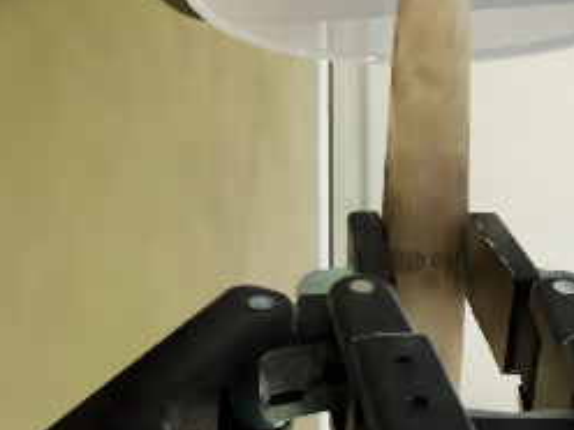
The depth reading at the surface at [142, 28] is 617 mm.
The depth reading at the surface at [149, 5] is 631 mm.
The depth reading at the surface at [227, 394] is 132 mm.
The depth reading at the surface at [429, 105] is 161 mm.
